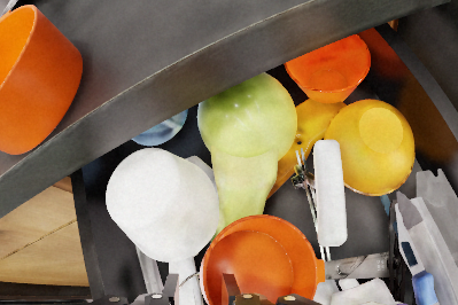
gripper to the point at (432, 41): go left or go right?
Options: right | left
right
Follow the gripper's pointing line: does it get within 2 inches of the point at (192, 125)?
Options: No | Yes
No
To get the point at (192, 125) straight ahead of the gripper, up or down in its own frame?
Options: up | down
up
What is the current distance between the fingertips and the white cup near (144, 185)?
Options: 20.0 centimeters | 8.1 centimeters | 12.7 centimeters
8.1 centimeters
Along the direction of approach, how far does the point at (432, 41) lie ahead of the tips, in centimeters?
0.9 centimeters
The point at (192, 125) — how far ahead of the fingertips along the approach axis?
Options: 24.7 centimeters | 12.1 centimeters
12.1 centimeters
